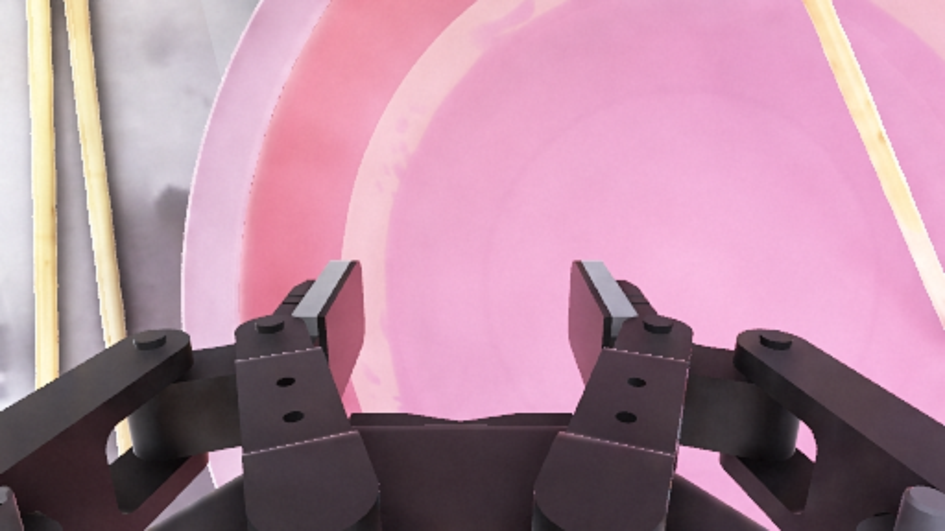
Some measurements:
The axial distance from the jaws to the long pale stick @ column 848, row 69 is 0.166 m.
The hand-frame displacement from the fingertips to the stick @ column 48, row 334 is 0.279 m left, 0.121 m down and 0.242 m forward.
The hand is nearer to either pixel column 436, row 13 or pixel column 34, row 52, and that one is pixel column 436, row 13.
Seen from the wrist camera, the long pale stick @ column 848, row 69 sits off the gripper axis vertically, at 0.049 m up.
The gap between the jaw tips and pixel column 52, row 207 is about 0.385 m.
To center on the long pale stick @ column 848, row 69, the arm must translate right.
